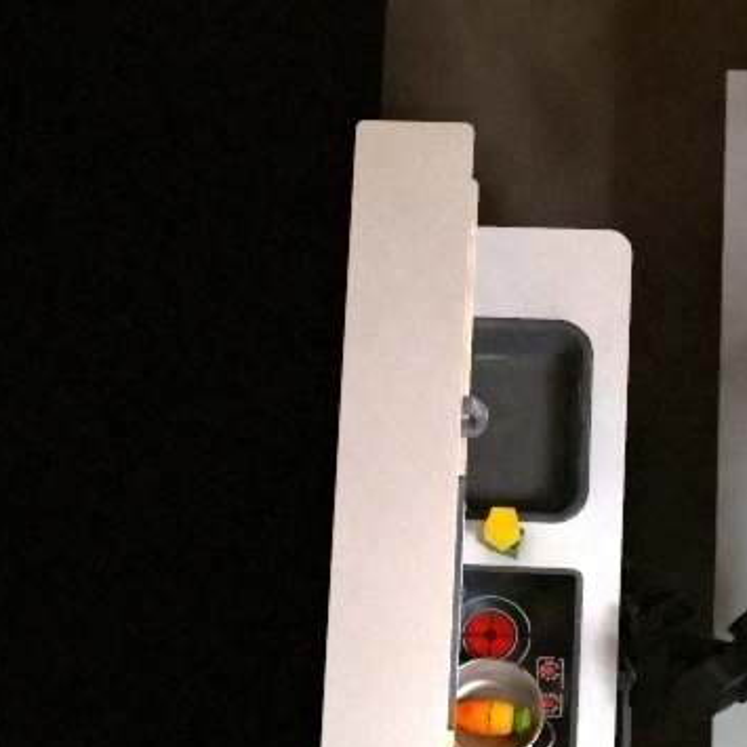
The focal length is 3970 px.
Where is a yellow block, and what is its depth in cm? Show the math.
Location: (501, 531)
Edge pixels: (501, 507), (501, 550)
Size in pixels = 550 - 507 = 43 px
True size ~ 4.8 cm
Distance = focal length * true size / size in pixels = 3970 * 4.8 / 43 = 443.2 cm
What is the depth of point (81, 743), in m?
4.954
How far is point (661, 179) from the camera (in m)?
5.193
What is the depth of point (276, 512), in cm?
504.9
